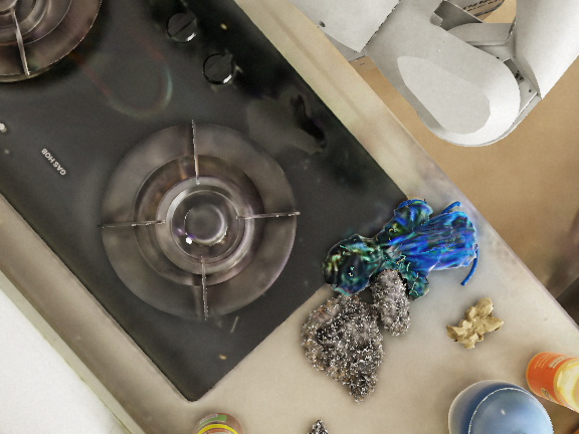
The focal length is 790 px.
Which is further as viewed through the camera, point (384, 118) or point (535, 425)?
point (384, 118)

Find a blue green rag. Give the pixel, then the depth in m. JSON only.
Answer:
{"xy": [414, 235], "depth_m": 1.065}

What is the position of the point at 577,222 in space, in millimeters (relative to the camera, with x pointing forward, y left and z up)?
(1932, -703, -13)

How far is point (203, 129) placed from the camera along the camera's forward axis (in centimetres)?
102.8

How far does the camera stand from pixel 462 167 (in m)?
1.905

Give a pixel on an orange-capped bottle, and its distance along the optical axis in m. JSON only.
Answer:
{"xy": [577, 392], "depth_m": 0.960}

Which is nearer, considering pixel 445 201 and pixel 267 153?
pixel 267 153

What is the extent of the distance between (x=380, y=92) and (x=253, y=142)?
91.8 centimetres

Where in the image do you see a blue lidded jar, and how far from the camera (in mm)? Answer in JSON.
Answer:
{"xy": [456, 410], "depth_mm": 1025}

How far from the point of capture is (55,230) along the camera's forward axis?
3.406 feet

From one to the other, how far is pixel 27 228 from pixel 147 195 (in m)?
0.163

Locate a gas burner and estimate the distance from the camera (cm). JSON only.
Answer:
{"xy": [125, 181], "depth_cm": 101.3}

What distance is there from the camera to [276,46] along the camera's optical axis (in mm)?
1100

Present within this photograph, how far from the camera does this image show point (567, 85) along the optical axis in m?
1.952

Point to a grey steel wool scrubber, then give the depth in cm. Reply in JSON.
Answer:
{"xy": [343, 345], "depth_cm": 105.2}

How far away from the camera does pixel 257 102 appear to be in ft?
3.552

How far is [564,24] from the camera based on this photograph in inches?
28.48

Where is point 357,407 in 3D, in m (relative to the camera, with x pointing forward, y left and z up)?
(1.081, -0.093, -0.261)

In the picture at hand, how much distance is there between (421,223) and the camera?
1.075 meters

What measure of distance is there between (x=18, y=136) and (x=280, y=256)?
381 millimetres

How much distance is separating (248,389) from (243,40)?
47.6 centimetres
